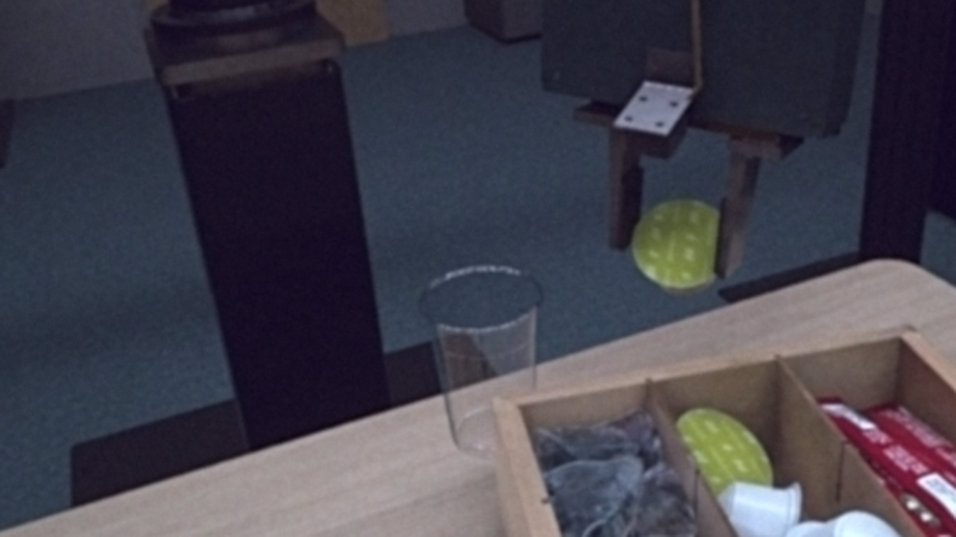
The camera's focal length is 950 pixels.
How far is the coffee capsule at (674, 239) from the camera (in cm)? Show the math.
Real span ≈ 5.2 cm
Edges: (673, 293), (676, 199)
Span in the image = √((676 − 673)² + (293 − 199)²) = 94 px
Depth = focal length × real span / span in the image = 950 × 5.2 / 94 = 52.6 cm
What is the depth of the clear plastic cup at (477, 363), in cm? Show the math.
Real span ≈ 5.6 cm
Edges: (439, 373), (536, 348)
Span in the image = √((536 − 439)² + (373 − 348)²) = 100 px
Depth = focal length × real span / span in the image = 950 × 5.6 / 100 = 53.2 cm
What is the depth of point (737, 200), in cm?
47.0
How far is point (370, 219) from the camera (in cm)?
239.7
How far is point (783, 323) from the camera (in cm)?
65.2
